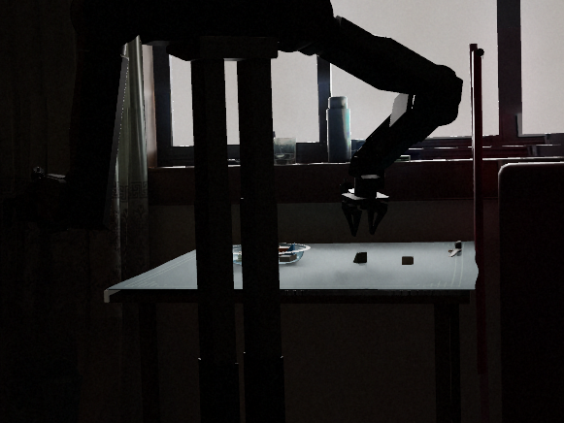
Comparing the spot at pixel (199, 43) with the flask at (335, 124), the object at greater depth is the flask at (335, 124).
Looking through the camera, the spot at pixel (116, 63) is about 186 cm away.
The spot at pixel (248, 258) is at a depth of 192 cm.
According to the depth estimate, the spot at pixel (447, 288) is 206 cm from the camera.
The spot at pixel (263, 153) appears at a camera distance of 188 cm.
